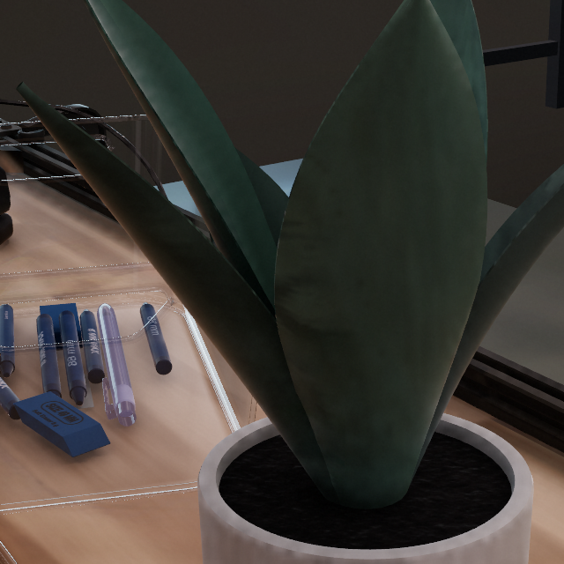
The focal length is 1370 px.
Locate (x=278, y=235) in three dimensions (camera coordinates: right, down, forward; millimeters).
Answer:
(-1, -14, 422)

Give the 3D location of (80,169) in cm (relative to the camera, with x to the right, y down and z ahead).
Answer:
(-4.8, -2.7, 33.0)

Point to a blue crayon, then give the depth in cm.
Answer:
[64,317], 69.3 cm

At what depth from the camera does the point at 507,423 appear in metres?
0.611

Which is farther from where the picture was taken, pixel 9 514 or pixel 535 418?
pixel 535 418

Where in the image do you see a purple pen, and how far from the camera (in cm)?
(108, 315), 71.1 cm

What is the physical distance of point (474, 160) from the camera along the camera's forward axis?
1.036ft

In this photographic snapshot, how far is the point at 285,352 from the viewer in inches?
13.96

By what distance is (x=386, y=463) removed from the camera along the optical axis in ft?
1.263

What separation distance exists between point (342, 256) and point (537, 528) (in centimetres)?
24.7

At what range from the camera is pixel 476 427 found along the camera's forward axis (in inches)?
17.42

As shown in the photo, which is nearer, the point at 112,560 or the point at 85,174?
the point at 85,174

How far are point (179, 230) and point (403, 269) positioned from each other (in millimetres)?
56

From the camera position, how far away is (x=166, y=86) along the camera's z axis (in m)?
0.373

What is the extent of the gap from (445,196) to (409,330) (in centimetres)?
4.2

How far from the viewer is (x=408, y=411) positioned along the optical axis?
368 millimetres

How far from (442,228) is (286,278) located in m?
0.039

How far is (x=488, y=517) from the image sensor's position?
398 mm

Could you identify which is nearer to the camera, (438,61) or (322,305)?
(438,61)

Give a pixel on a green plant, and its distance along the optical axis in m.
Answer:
(373, 259), 0.316 m
